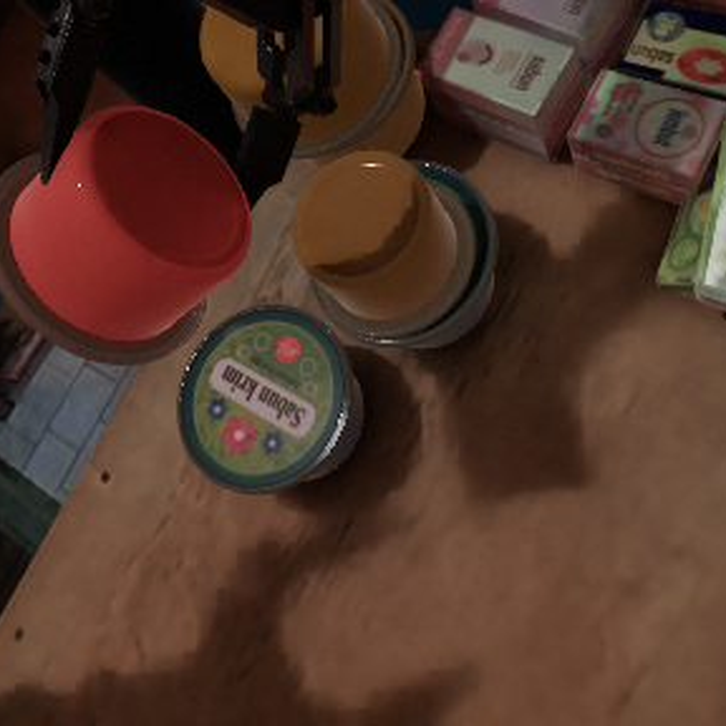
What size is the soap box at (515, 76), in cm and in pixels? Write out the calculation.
Physical size ≈ 9.1 cm
Edges: (431, 43), (569, 98)
Size in pixels = √((569 − 431)² + (98 − 43)²) = 149 px
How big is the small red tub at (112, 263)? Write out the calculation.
Physical size ≈ 9.1 cm
Edges: (49, 307), (211, 145)
Size in pixels = √((211 − 49)² + (307 − 145)²) = 229 px
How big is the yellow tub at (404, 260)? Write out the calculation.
Physical size ≈ 9.2 cm
Edges: (326, 166), (421, 310)
Size in pixels = √((421 − 326)² + (310 − 166)²) = 173 px
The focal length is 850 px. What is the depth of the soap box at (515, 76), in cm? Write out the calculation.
Depth = focal length × physical size / size in pixels = 850 × 9.1 / 149 = 51.9 cm
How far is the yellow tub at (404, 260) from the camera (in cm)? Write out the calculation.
Depth = focal length × physical size / size in pixels = 850 × 9.2 / 173 = 45.2 cm
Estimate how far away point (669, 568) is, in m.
0.453
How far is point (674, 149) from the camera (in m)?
0.463
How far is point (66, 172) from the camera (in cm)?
29.7
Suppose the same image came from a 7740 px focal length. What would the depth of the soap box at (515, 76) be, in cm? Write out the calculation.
Depth = focal length × physical size / size in pixels = 7740 × 9.1 / 149 = 472.7 cm
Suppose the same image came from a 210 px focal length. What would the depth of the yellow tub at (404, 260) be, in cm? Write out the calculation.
Depth = focal length × physical size / size in pixels = 210 × 9.2 / 173 = 11.2 cm
